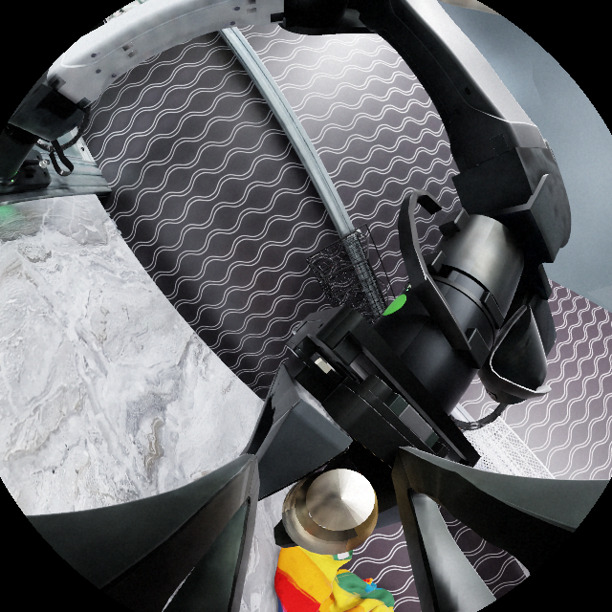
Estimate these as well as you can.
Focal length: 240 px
[request] how much further does the gripper need to advance to be level with the spot at pixel (126,387)
Answer in centimeters. Reply in plain English.
[reply] That'd be 15.0 cm.
[request] Looking at the image, how far left or right of the fingertips is the spot at pixel (80,350) (centimeters)? Reply in plain English.
[reply] Roughly 24.3 cm to the left for the spot at pixel (80,350).
[request] How far off are the gripper fingertips from the spot at pixel (172,438) (centimeters)? Reply in plain English.
[reply] I'd put it at 26.7 cm.
[request] Which direction and how far sideways to align the fingertips with the spot at pixel (126,387) (centimeters)? Reply in plain English.
[reply] Should be 21.3 cm to the left.
[request] Work out how far the spot at pixel (80,350) is from the camera's viewpoint. Answer in centimeters. Reply in plain English.
[reply] It's about 17.2 cm away.
